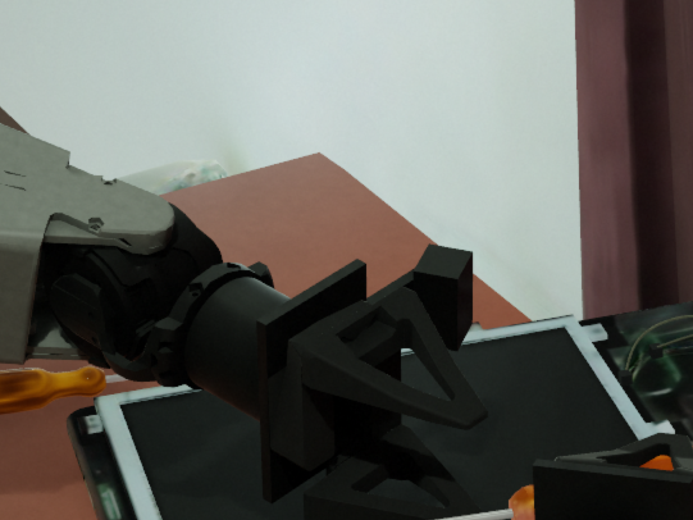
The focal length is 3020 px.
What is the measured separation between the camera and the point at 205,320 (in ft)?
4.565

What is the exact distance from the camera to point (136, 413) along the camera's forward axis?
5.267 ft

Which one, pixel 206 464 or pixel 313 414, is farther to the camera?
pixel 206 464

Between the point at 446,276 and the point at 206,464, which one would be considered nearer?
the point at 446,276

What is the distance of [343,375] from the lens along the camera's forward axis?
132.2cm

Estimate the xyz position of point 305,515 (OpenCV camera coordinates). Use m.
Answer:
(-0.019, 0.116, 1.373)

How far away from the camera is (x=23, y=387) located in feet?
5.450

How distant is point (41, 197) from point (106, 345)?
0.249 ft

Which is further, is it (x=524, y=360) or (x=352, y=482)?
(x=524, y=360)

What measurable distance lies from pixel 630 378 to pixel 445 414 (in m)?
0.329

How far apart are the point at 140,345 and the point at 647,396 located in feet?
1.046

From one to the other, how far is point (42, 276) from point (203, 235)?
9.2cm

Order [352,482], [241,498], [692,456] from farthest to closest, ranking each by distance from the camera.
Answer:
[241,498], [352,482], [692,456]

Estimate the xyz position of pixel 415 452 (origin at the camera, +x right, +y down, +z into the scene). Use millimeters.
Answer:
(32, 89, 1387)

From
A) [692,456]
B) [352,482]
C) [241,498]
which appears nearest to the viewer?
[692,456]

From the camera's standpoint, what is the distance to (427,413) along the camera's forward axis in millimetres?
1315

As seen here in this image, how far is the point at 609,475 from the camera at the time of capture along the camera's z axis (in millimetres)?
1204

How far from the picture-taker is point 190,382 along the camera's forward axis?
1.417 metres

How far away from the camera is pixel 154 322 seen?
4.698 ft

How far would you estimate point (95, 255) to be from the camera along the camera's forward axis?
1.419 meters

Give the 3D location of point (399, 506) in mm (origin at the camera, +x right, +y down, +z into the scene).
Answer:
(24, 110, 1353)

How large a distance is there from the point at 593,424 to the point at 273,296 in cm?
25.1

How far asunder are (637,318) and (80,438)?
0.320 metres
